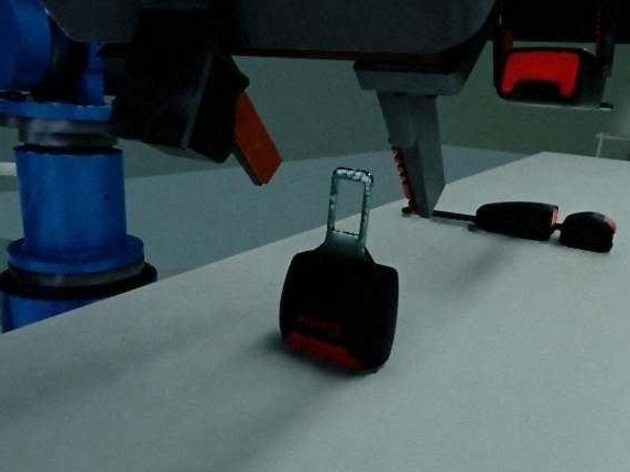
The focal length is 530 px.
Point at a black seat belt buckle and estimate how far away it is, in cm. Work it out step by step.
Location: (568, 77)
Edge pixels: (553, 107), (557, 47)
Size in pixels = sqrt((557 - 553)**2 + (107 - 47)**2) = 60 px
True size ~ 3.4 cm
Depth = focal length * true size / size in pixels = 530 * 3.4 / 60 = 30.0 cm
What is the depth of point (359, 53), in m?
0.125
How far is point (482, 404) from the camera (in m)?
0.222
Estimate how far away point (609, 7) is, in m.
0.312
